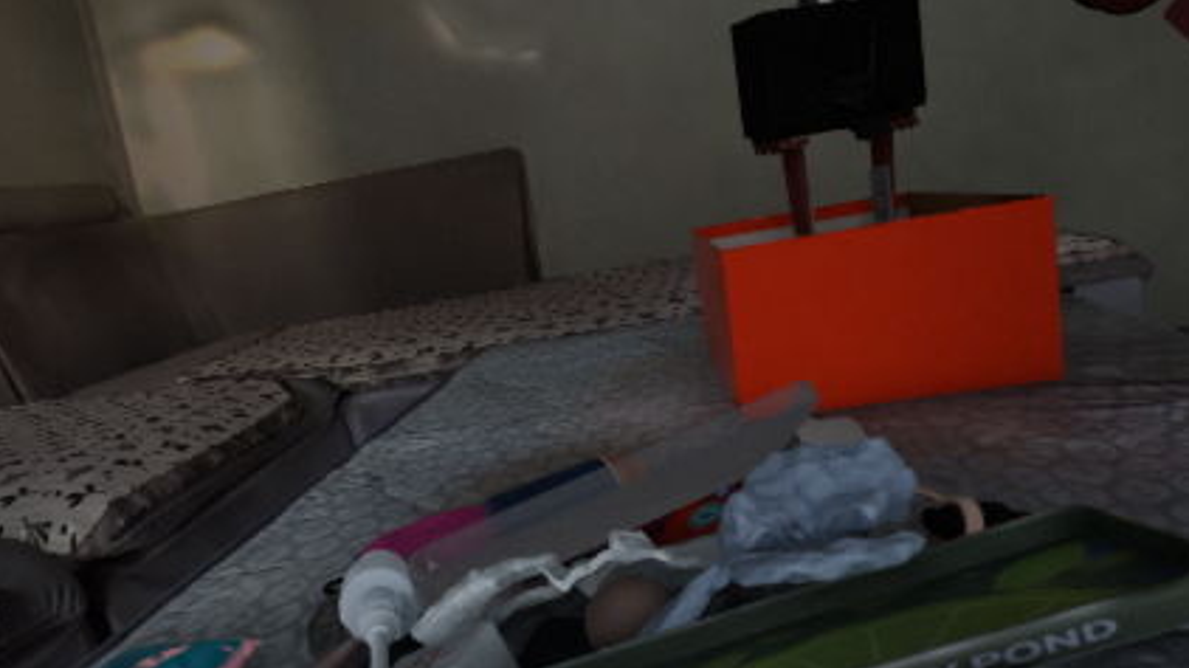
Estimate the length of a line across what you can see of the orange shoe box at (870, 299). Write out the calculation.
True span ≈ 23.5 cm
Endpoints: (704, 322), (1059, 275)
Span in the image = sqrt((1059 - 704)^2 + (322 - 275)^2) = 358 px
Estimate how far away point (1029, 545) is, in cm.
23.0
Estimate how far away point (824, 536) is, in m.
0.264
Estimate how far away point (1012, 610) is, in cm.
19.7
